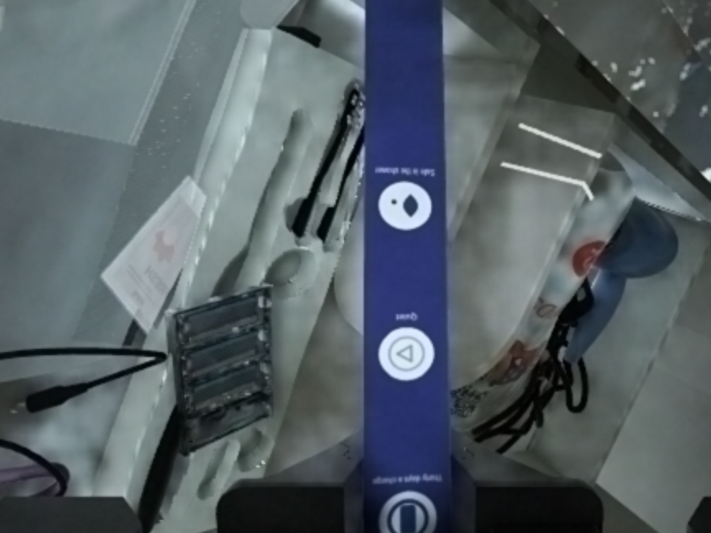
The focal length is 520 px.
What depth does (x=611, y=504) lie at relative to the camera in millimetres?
576

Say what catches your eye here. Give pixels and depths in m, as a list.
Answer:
- blue hair dryer (644,241): 0.436 m

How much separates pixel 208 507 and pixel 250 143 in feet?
0.672

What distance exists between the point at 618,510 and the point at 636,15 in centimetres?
56.4

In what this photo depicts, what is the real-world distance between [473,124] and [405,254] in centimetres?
15.4

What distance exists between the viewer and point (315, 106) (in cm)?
25.1

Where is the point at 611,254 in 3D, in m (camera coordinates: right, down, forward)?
(0.227, -0.011, 0.443)

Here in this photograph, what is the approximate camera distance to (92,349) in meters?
0.238

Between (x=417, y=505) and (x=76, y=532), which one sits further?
(x=417, y=505)

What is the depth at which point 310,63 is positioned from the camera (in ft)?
0.788

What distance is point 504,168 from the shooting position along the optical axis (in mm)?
383

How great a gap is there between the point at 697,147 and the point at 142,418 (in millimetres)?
339

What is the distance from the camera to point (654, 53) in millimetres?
190

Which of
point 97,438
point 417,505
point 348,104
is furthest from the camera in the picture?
point 97,438

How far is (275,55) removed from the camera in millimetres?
228

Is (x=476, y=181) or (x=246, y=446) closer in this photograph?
(x=476, y=181)

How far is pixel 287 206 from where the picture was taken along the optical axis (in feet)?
0.866

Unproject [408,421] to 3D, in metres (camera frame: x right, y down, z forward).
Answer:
(0.015, 0.042, 0.144)
